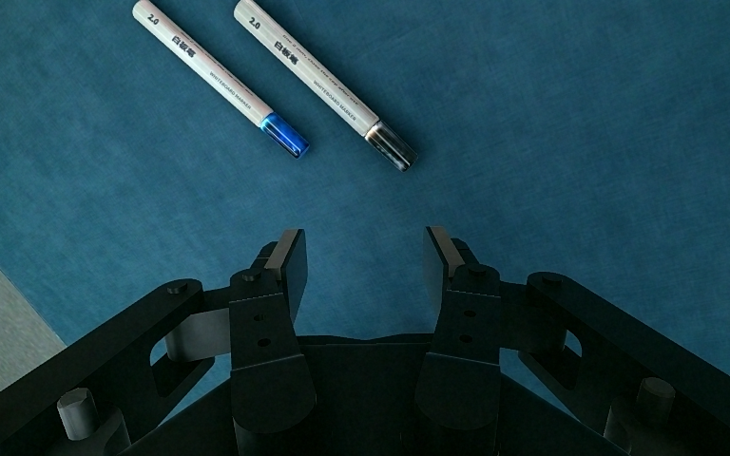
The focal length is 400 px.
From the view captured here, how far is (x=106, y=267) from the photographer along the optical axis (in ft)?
1.348

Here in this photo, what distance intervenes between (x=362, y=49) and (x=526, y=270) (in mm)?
181

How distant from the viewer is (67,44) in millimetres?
305

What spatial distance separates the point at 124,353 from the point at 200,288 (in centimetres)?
2.6

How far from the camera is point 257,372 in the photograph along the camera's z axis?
6.4cm

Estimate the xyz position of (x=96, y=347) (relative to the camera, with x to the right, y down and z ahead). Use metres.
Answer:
(-0.056, 0.025, 0.084)

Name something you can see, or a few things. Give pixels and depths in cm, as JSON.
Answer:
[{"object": "white marker", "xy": [259, 28], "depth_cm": 24.2}]

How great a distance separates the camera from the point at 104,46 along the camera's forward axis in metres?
0.296

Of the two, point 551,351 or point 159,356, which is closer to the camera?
point 551,351

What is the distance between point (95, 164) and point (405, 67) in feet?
0.931

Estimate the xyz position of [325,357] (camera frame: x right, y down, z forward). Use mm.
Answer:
(-8, 26, 81)

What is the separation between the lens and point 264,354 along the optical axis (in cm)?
7.2

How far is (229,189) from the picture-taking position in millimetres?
322

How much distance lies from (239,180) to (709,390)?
29.9 centimetres

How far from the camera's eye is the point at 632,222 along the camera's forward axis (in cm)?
24.5

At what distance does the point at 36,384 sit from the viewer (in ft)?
0.242

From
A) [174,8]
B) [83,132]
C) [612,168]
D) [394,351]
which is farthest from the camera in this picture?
[83,132]

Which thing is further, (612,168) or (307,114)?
(307,114)
